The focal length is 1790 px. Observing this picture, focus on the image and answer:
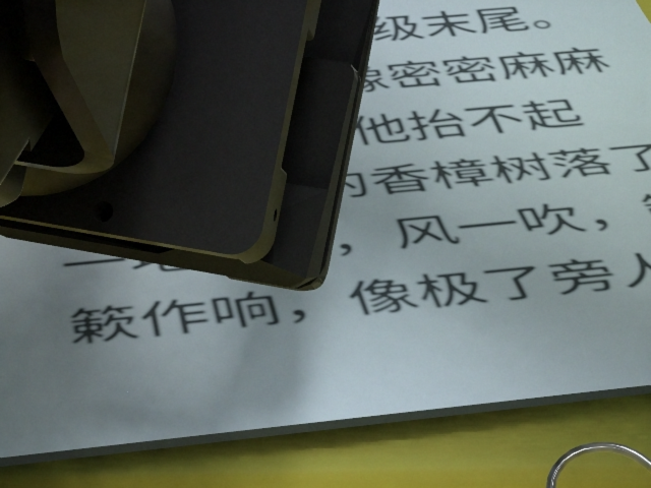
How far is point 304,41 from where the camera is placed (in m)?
0.344

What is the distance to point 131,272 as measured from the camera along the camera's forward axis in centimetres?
42.8

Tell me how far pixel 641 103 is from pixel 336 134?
169mm

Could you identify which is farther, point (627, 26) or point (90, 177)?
point (627, 26)

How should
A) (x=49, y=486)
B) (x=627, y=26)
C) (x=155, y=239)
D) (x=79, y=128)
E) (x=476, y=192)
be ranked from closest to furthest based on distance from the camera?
(x=79, y=128) < (x=155, y=239) < (x=49, y=486) < (x=476, y=192) < (x=627, y=26)

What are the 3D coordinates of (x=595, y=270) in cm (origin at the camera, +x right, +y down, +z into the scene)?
(6.5, 0.6, 42.9)

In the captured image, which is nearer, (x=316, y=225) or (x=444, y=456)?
(x=316, y=225)

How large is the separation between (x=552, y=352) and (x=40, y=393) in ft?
0.372

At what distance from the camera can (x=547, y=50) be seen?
1.721 feet

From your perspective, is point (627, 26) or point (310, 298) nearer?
point (310, 298)

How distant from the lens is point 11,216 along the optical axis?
342mm

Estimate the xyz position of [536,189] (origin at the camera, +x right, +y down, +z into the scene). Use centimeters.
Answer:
(5.4, -1.4, 46.2)

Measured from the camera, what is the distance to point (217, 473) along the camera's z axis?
37.5 cm

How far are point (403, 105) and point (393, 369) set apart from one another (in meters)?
0.124

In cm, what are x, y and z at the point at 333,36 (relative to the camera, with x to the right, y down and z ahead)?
(0.2, -4.3, 36.8)

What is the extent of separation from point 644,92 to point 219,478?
0.197 meters

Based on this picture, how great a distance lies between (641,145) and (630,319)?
0.279 feet

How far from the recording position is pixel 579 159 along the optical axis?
476 millimetres

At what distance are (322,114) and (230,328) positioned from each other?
7.0cm

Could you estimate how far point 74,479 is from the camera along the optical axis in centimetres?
37.3

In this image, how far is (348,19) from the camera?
1.208 feet

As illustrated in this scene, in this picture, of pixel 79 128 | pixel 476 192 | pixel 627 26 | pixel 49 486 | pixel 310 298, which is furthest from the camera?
pixel 627 26

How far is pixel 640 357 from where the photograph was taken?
1.307ft
